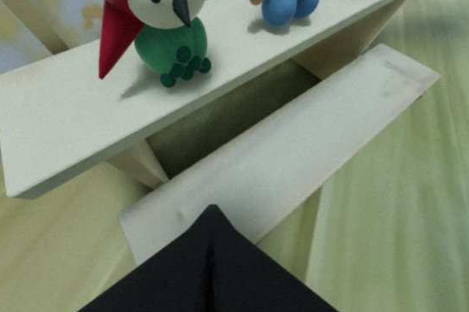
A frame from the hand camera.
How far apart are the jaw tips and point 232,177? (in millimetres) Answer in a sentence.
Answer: From the fingertips, the distance to point 232,177 comes to 33 mm.
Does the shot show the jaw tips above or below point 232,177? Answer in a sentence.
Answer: The jaw tips appear below point 232,177 in the shot.
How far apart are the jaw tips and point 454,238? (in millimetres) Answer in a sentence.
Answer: From the fingertips, the distance to point 454,238 comes to 213 mm.
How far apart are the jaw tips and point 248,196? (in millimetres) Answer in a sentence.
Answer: From the fingertips, the distance to point 248,196 comes to 31 mm.
